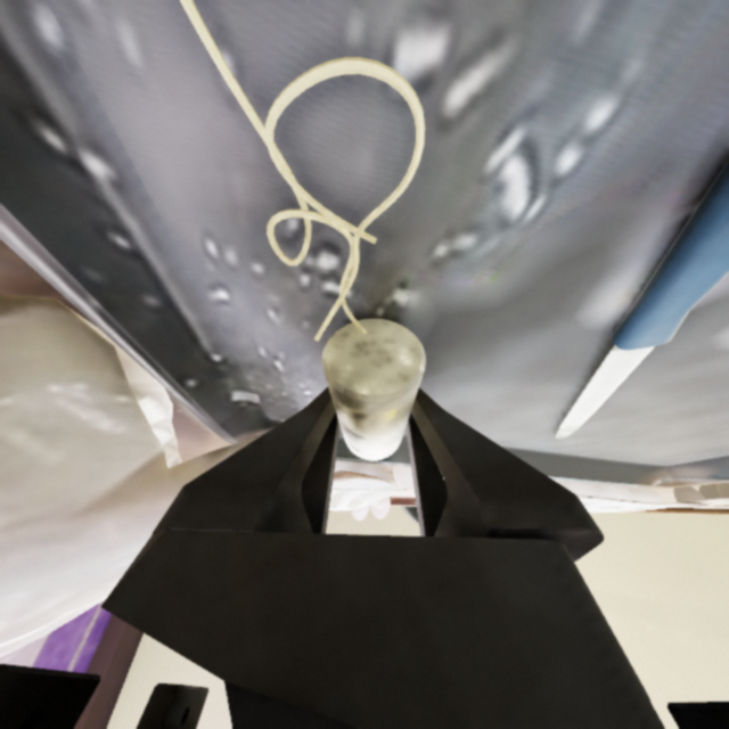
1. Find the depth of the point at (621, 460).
23 centimeters
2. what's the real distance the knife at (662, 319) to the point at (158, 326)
16 centimeters
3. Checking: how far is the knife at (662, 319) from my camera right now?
7 centimeters
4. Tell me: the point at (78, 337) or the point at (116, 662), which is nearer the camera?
the point at (78, 337)
